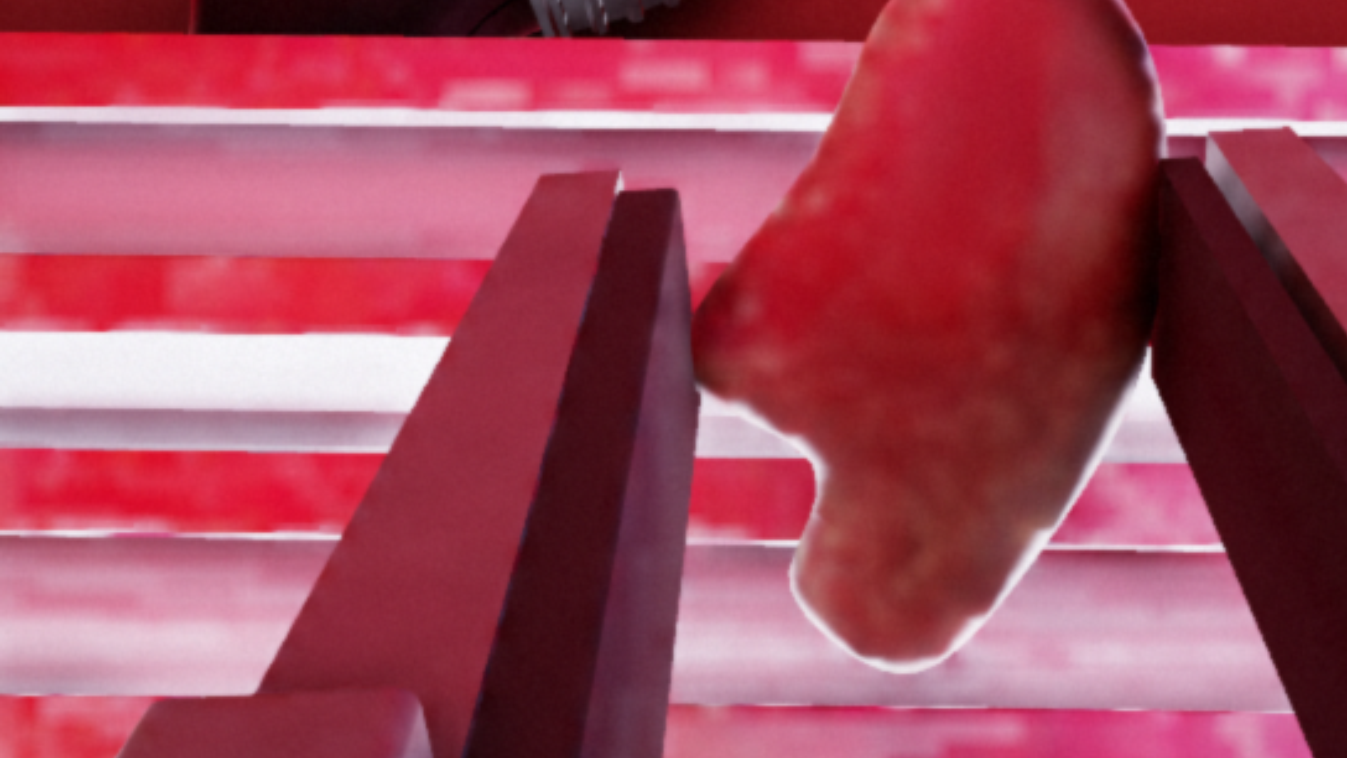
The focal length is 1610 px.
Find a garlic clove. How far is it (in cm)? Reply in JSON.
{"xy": [971, 281], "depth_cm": 7.8}
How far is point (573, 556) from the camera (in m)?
0.051
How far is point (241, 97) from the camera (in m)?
0.129
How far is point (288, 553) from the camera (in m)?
0.135
